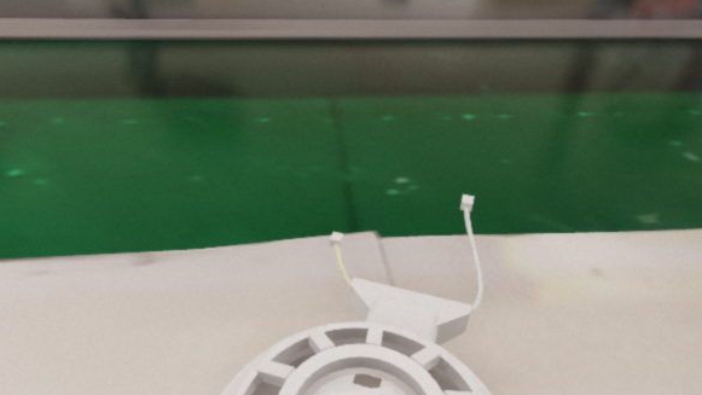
Between the spot at pixel (370,307) and the spot at pixel (257,373), the object deeper in the scene is the spot at pixel (370,307).
Measured from the camera, the white housing at pixel (367,388) is 8.4 cm away.
Of the spot at pixel (297,377) and the spot at pixel (425,307), the shallower in depth is the spot at pixel (297,377).
The real-world distance between the white housing at pixel (367,388) and the spot at pixel (370,307) is approximately 4.1 cm.
